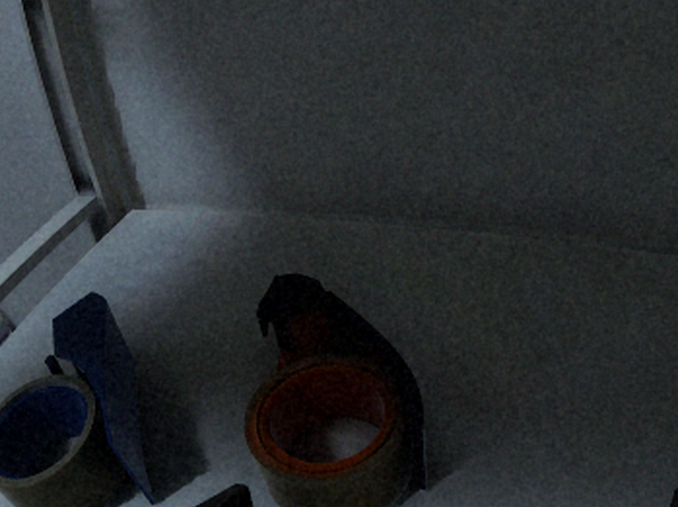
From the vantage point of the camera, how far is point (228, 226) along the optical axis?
1.828 ft

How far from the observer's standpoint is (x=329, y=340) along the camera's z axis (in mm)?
360

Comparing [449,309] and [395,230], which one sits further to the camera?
[395,230]

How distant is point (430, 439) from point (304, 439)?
0.077 m

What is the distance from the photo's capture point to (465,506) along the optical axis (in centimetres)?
27.7

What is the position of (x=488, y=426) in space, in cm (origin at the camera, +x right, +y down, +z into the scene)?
(8.9, 10.3, 31.9)

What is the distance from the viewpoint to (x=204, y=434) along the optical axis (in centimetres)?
34.4

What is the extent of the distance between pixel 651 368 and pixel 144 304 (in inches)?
15.86

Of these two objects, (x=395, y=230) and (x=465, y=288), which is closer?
(x=465, y=288)

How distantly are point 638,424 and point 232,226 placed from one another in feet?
1.334

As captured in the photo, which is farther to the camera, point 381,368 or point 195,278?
point 195,278

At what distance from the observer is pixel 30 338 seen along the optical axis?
0.452 m

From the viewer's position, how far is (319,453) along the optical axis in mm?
321

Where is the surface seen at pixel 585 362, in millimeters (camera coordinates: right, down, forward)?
(165, 72, 349)

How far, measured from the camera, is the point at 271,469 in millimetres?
262

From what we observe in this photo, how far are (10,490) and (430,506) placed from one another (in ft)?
0.778

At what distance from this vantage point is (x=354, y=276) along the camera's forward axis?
0.461m
